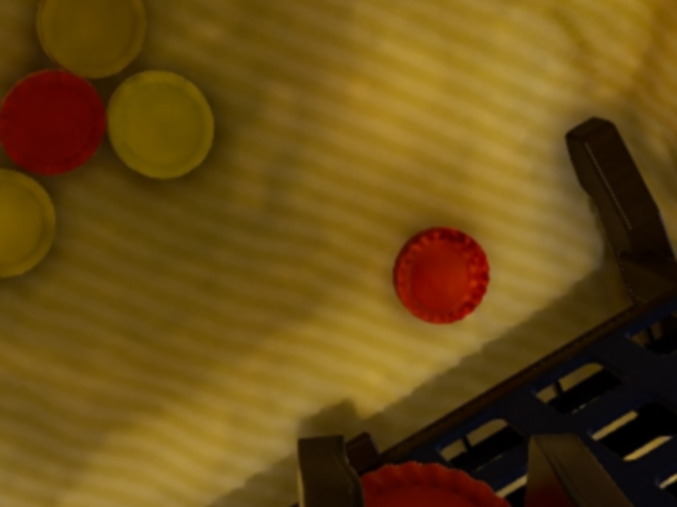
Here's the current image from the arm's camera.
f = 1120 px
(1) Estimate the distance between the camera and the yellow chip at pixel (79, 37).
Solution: 329 millimetres from the camera.
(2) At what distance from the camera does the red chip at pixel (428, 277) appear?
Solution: 373 millimetres, roughly.
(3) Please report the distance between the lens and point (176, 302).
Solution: 358 millimetres from the camera.
